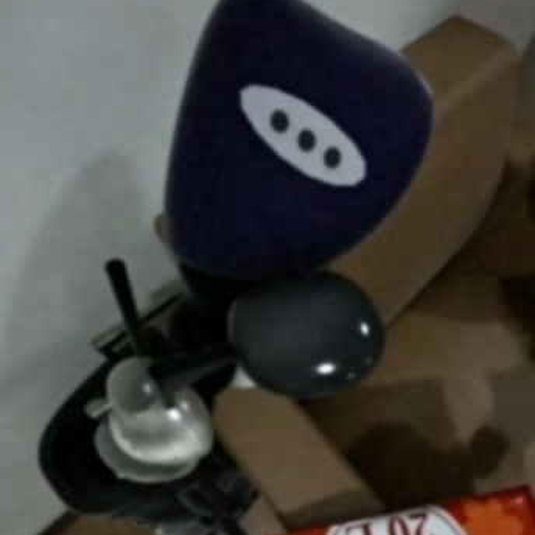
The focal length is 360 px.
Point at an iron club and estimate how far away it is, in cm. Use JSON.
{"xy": [137, 384], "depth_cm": 25.5}
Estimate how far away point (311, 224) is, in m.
0.180
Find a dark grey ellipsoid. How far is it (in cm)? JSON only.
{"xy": [327, 319], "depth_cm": 18.3}
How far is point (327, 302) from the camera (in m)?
0.187
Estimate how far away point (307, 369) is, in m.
0.179
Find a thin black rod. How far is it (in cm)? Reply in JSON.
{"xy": [125, 300], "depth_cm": 19.3}
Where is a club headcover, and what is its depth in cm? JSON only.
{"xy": [332, 146], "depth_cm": 16.8}
